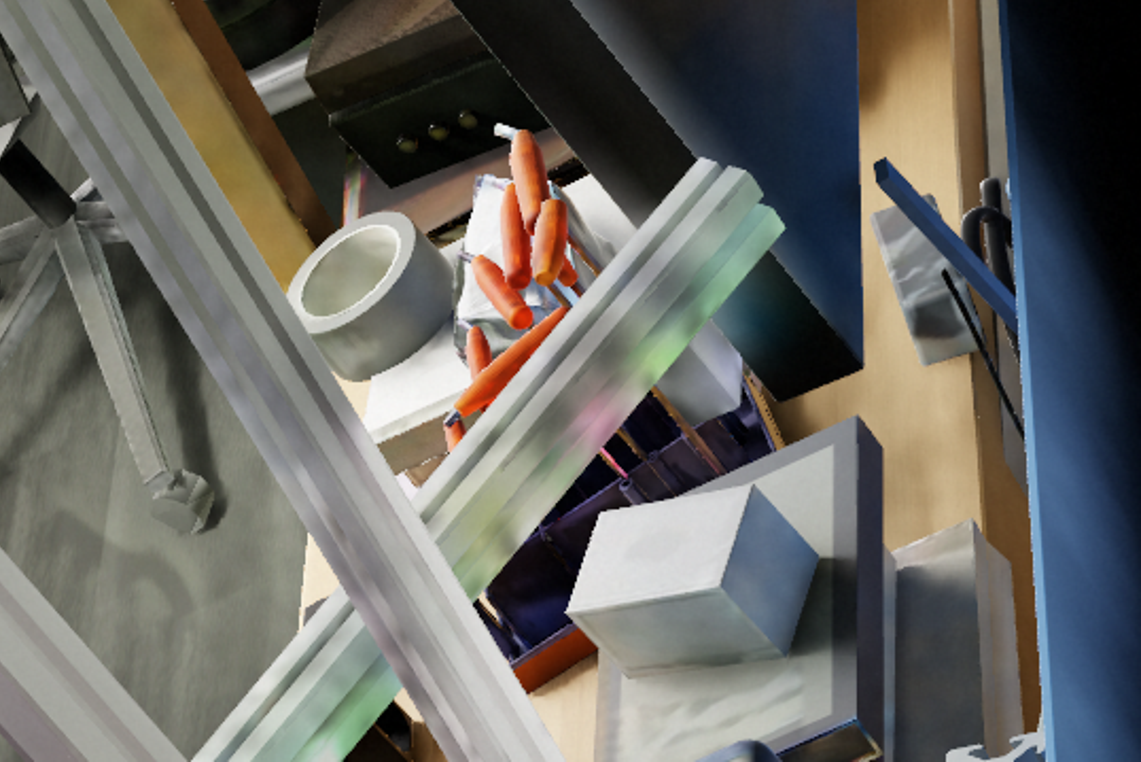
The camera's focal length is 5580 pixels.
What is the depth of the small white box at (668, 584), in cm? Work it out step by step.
True size ≈ 13.6 cm
Edge pixels: (570, 598), (816, 564)
Size in the image = sqrt((816 - 570)^2 + (598 - 564)^2) = 248 px
Depth = focal length * true size / size in the image = 5580 * 13.6 / 248 = 306.0 cm
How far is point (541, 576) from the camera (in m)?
3.426
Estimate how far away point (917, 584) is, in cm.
318.2
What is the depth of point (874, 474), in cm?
310.9
